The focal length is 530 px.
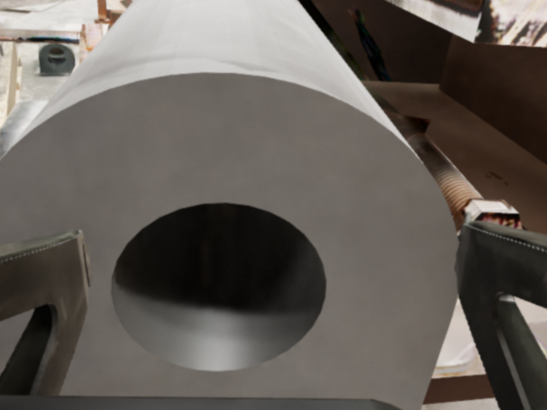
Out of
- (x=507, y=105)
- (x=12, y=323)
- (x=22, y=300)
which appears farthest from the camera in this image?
(x=507, y=105)

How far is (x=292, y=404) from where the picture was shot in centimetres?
3.1

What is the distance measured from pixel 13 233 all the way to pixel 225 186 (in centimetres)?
6.6

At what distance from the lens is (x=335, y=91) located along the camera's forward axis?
0.154 meters

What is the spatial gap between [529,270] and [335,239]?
0.091 metres

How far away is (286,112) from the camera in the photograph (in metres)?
0.148

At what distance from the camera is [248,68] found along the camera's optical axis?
14.7 cm

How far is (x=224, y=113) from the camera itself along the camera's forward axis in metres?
0.146

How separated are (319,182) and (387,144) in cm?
2.3

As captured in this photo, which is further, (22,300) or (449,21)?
(449,21)

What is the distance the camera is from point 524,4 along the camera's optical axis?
0.199 meters

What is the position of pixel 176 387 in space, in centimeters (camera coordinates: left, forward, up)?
(3.7, 19.8, -6.9)

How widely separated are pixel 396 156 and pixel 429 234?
0.106 ft

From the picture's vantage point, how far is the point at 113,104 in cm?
14.2

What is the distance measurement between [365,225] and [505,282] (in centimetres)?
8.0

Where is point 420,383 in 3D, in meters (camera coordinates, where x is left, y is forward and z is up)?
(-0.058, 0.209, -0.071)

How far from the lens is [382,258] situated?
0.176 meters

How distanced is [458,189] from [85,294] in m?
0.188

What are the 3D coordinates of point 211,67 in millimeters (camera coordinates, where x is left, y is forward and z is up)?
(17, 145, 38)

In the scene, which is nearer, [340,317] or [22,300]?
[22,300]

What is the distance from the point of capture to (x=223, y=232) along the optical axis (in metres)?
0.278

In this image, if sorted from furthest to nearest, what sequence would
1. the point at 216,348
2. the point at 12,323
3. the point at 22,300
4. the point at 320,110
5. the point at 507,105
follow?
the point at 507,105 → the point at 216,348 → the point at 12,323 → the point at 320,110 → the point at 22,300

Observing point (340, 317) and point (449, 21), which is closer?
point (340, 317)
